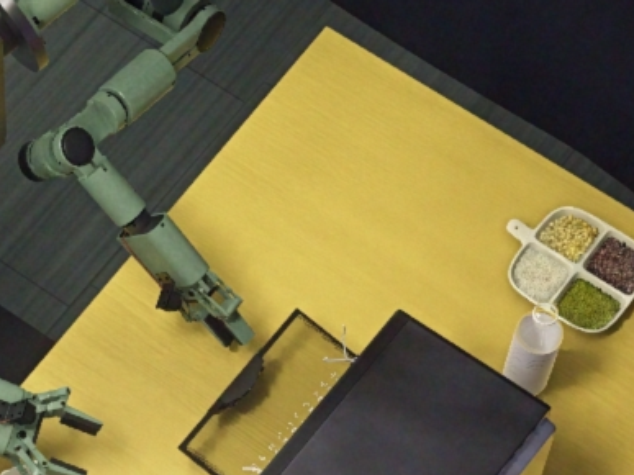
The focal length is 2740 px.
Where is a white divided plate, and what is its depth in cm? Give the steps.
Position in the image: (533, 236)
Edge pixels: (507, 224), (631, 301)
Apparent size = sqrt((631 - 507)^2 + (301 - 224)^2) = 146 px
Real size ≈ 19.4 cm
Distance from the camera = focal length * real size / apparent size = 2740 * 19.4 / 146 = 364.1 cm
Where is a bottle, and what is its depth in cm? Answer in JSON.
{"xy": [534, 334], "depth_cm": 346.6}
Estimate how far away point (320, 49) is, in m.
3.849
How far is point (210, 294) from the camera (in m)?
3.546
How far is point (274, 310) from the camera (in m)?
3.663
